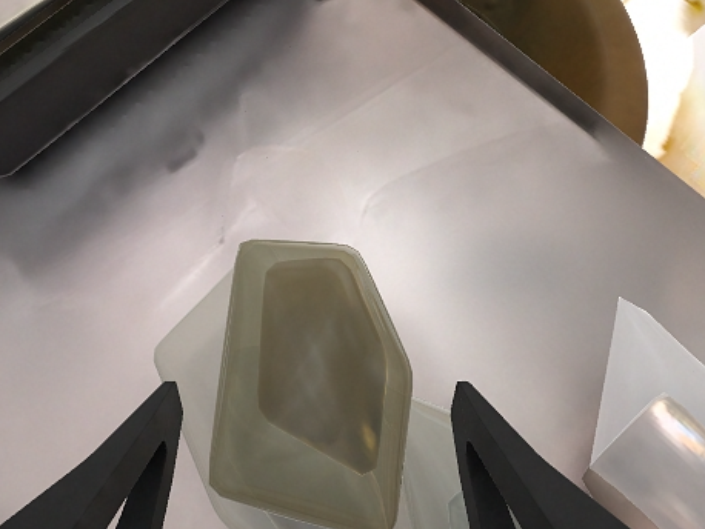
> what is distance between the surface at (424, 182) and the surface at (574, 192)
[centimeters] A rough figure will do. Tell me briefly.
I get 6 cm.
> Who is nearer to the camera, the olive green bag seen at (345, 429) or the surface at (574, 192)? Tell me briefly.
The olive green bag seen at (345, 429) is nearer.
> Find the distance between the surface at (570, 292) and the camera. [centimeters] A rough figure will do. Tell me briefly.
It's 20 cm away.
